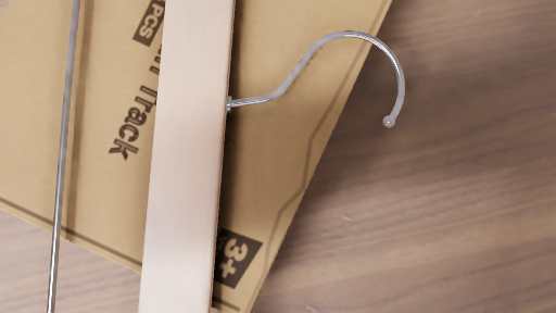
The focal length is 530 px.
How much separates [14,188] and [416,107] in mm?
204

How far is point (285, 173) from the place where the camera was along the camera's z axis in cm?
22.0

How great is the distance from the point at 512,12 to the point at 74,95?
239mm

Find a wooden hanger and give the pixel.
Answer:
[167, 277]

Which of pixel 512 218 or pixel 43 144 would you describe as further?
pixel 512 218

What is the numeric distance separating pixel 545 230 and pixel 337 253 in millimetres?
116

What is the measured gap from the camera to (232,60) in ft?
0.730

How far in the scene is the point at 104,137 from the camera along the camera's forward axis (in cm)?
21.8

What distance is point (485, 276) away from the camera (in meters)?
0.287

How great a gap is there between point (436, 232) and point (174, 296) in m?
0.153

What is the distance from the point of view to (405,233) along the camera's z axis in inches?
11.32

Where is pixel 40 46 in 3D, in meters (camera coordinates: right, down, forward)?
(-0.099, -0.046, 0.220)

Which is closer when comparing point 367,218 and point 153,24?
point 153,24

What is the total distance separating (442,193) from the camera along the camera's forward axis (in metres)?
0.290

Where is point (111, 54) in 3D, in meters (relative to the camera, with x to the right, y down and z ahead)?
(-0.070, -0.043, 0.221)

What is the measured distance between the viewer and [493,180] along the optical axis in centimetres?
29.2

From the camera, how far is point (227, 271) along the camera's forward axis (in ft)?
0.708
